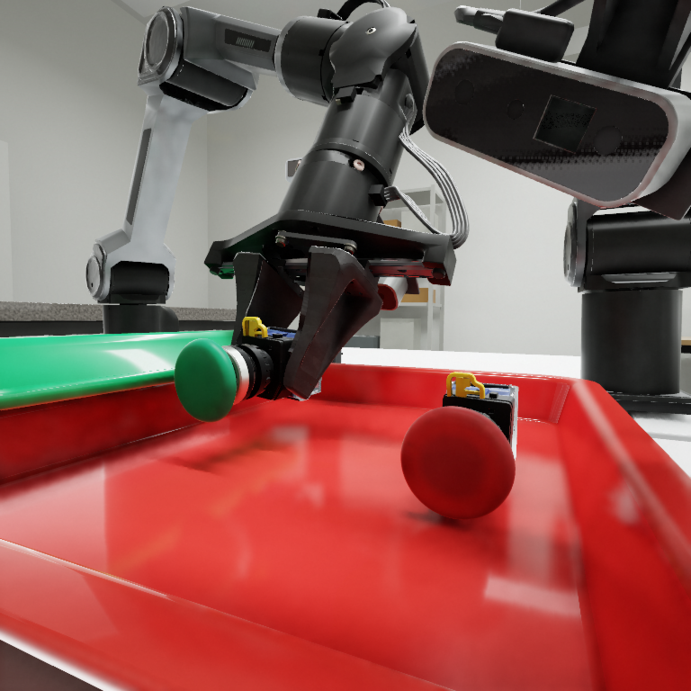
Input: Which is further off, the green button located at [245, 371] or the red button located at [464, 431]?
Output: the green button
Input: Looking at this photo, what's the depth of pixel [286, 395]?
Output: 9.1 inches
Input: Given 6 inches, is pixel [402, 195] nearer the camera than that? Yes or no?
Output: no
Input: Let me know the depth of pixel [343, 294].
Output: 9.7 inches
